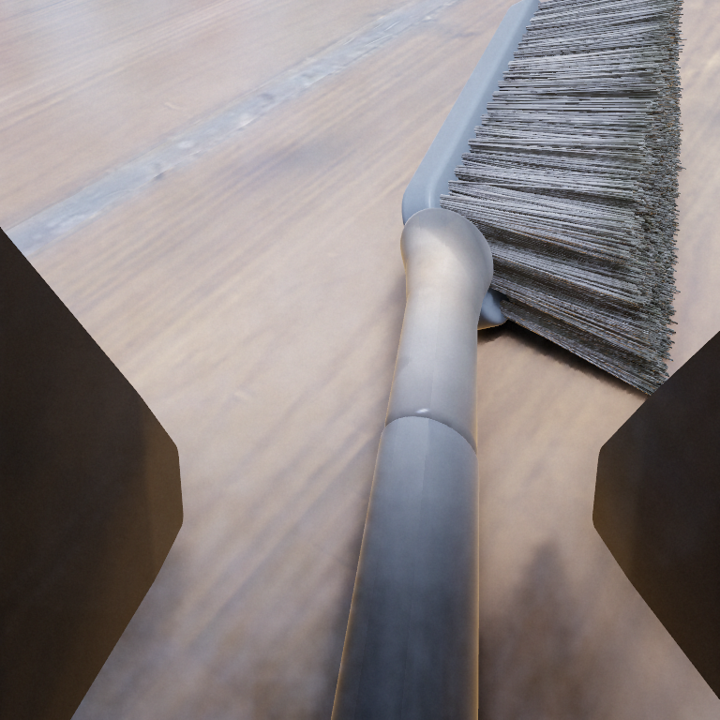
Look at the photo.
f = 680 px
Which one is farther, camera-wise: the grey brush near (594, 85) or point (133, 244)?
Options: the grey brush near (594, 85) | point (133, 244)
point (133, 244)
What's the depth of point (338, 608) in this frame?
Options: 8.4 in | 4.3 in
4.3 in
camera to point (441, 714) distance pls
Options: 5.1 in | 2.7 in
2.7 in
